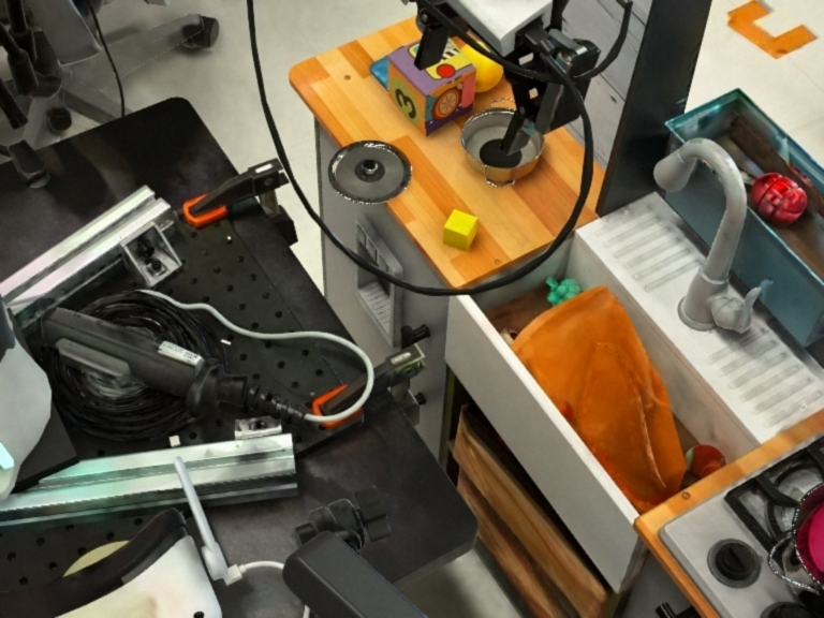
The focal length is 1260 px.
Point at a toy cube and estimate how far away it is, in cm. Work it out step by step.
Location: (432, 87)
Edges: (396, 106), (463, 54)
Apparent size = sqrt((463 - 396)^2 + (106 - 54)^2) = 85 px
Actual size ≈ 10.6 cm
Depth = focal length * actual size / apparent size = 1260 * 10.6 / 85 = 157.1 cm
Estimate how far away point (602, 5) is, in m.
1.366
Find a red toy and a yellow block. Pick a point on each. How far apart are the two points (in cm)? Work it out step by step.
Red toy: at (771, 196), depth ≈ 127.7 cm
Yellow block: at (466, 225), depth ≈ 140.5 cm
Gap in the image plane ≈ 30.5 cm
Depth gap = 140.5 - 127.7 = 12.8 cm
Total distance = sqrt(gap in the image plane^2 + depth gap^2) = sqrt(30.5^2 + 12.8^2) = 33.1 cm
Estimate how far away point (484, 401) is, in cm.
147.0
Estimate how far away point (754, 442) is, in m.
1.298
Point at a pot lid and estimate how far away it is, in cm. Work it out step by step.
Location: (359, 180)
Edges: (328, 172), (411, 172)
Apparent size = 411 - 328 = 83 px
Actual size ≈ 9.8 cm
Depth = focal length * actual size / apparent size = 1260 * 9.8 / 83 = 148.8 cm
